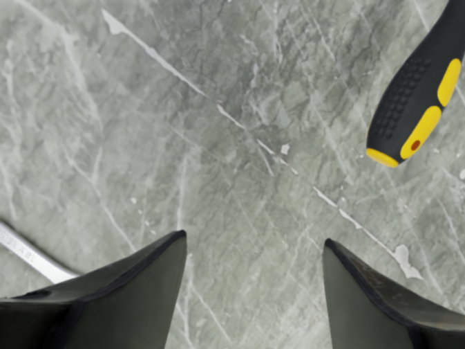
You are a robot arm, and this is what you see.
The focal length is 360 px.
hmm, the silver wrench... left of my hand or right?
left

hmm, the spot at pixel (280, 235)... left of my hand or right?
right

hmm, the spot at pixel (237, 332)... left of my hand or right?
left

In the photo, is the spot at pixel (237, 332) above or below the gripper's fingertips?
below

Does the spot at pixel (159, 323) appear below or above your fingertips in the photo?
below

